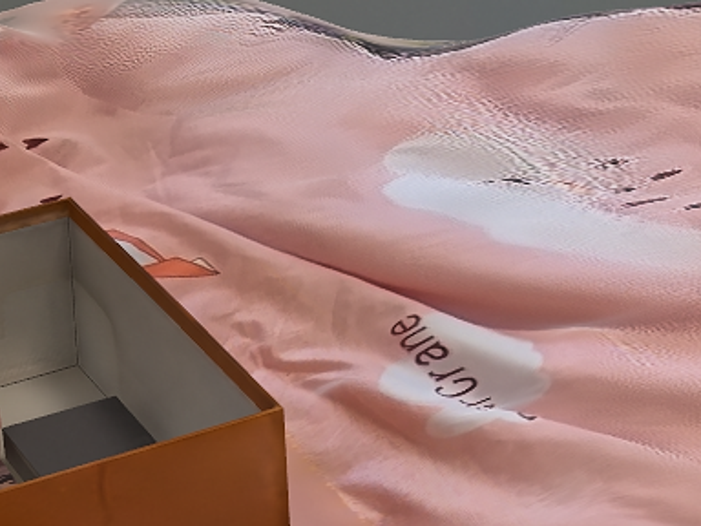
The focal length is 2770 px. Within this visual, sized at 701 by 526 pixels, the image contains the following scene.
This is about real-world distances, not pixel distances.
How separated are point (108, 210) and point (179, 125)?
0.340 feet

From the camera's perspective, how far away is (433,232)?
174.3 cm

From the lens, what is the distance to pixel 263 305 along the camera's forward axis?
1.705m

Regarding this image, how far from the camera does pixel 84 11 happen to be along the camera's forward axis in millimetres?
2054

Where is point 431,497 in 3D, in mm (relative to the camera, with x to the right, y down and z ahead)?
(45, 129, 1516)

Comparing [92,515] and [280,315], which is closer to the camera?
[92,515]

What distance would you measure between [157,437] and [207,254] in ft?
0.647

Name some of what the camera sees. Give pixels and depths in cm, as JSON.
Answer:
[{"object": "pink duvet", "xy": [318, 284], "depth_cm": 170.2}]

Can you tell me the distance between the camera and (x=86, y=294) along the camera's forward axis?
1.632 meters

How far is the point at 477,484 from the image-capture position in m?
1.499

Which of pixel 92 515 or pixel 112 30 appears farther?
pixel 112 30

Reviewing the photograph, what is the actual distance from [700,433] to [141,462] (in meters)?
0.320

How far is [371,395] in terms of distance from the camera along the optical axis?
1593mm

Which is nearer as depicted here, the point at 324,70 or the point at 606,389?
the point at 606,389

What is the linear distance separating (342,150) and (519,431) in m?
0.372

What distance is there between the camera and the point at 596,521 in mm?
1425

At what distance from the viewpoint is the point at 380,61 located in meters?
2.013

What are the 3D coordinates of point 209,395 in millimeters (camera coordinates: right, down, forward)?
(-76, 71, 1486)
